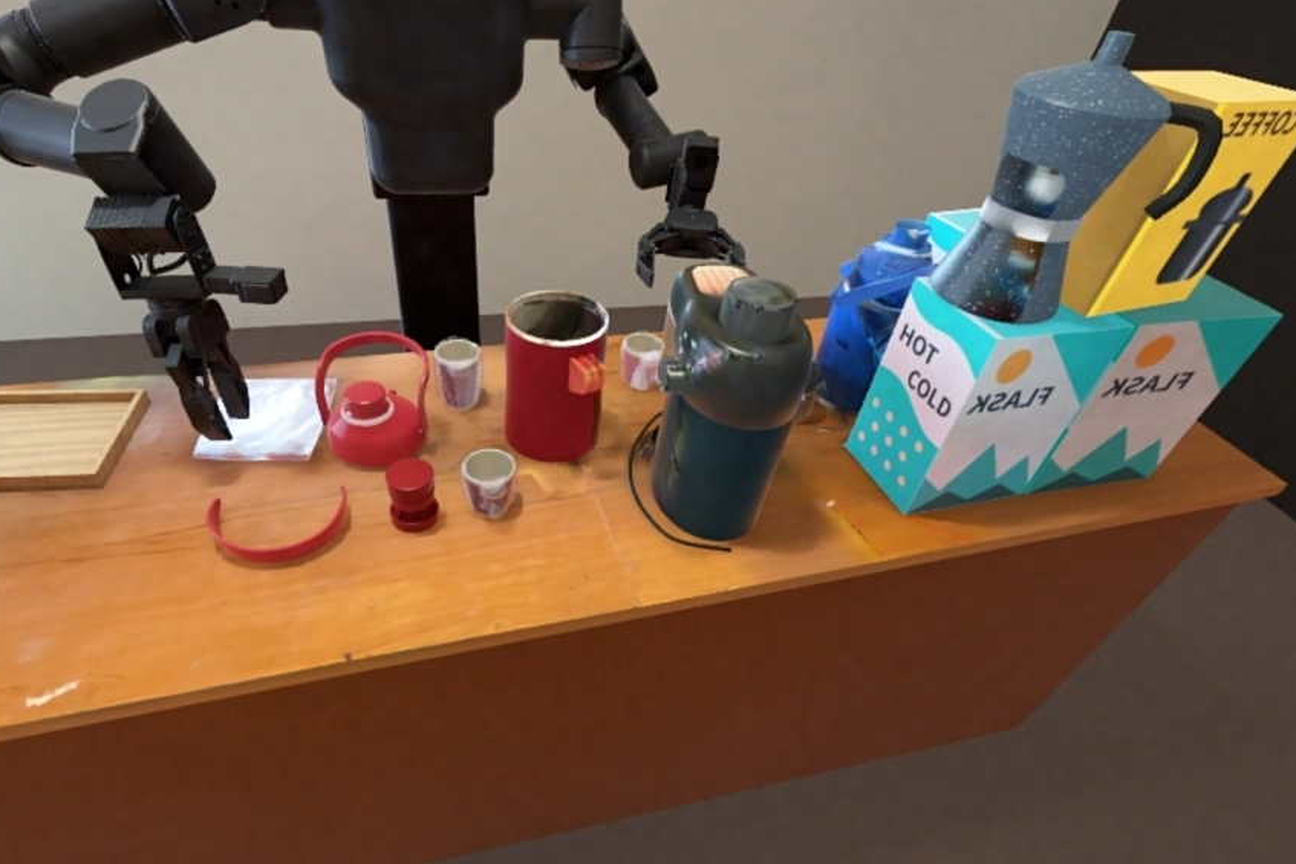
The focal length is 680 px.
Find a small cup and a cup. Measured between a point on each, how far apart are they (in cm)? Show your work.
Small cup: at (485, 493), depth ~ 81.0 cm
Cup: at (455, 390), depth ~ 99.4 cm
Gap in the image plane ~ 16.1 cm
Depth gap = 99.4 - 81.0 = 18.4 cm
Distance = sqrt(gap in the image plane**2 + depth gap**2) = sqrt(16.1**2 + 18.4**2) = 24.4 cm
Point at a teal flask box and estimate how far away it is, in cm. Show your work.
Pixel: (987, 389)
Edges: (881, 361), (1060, 435)
Size in pixels = sqrt((1060 - 881)**2 + (435 - 361)**2) = 194 px
Physical size ~ 24.6 cm
Depth = focal length * physical size / size in pixels = 680 * 24.6 / 194 = 86.2 cm
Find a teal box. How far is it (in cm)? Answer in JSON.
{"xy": [1166, 378], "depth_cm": 87.4}
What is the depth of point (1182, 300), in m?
0.853
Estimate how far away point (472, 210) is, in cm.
121.0
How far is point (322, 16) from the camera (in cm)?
83.0
